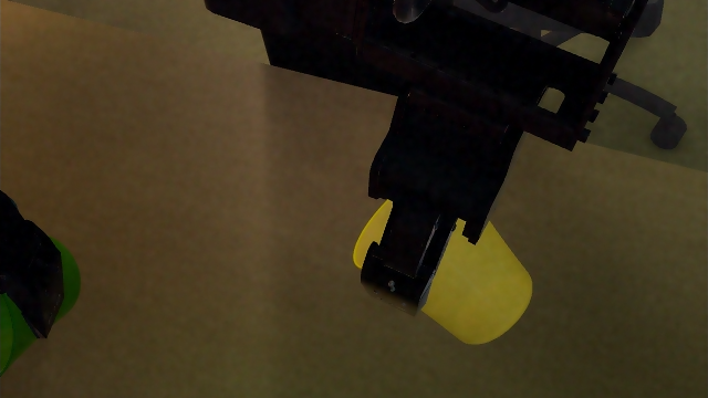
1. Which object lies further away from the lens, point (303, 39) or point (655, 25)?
The more distant is point (655, 25).
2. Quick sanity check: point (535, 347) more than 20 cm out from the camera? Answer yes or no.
Yes
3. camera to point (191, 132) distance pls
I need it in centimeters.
70.4 cm or so.
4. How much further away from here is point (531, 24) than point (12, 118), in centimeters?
I'd say 47.4 cm.
